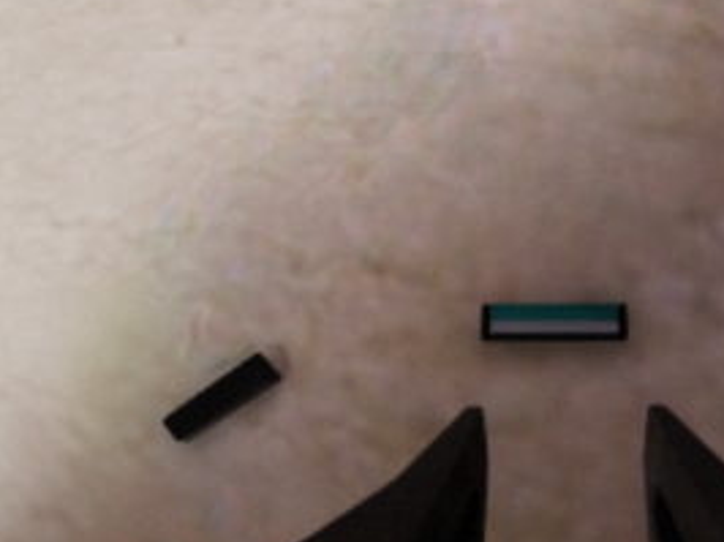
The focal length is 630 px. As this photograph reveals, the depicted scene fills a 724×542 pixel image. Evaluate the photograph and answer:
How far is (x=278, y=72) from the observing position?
0.235 meters

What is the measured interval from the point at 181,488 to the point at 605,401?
12.8 centimetres

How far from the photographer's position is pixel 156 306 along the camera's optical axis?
0.210 metres

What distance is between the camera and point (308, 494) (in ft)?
0.563

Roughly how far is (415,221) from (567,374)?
0.066 metres

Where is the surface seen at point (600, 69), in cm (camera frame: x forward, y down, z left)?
(19.7, -7.0, -7.8)

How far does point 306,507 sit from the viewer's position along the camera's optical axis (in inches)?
6.70

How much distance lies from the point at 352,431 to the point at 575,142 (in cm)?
11.1

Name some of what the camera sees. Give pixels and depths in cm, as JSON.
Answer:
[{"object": "small black bar", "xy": [194, 418], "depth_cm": 18.6}, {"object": "razor cartridge", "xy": [556, 320], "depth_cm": 16.5}]

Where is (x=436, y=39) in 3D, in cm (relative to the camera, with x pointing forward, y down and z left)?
(22.0, -8.4, -2.4)

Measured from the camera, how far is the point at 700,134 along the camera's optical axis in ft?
0.581

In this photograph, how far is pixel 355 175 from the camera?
206mm

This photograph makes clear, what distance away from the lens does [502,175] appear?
19.1 centimetres

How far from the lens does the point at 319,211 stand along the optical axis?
0.205 meters
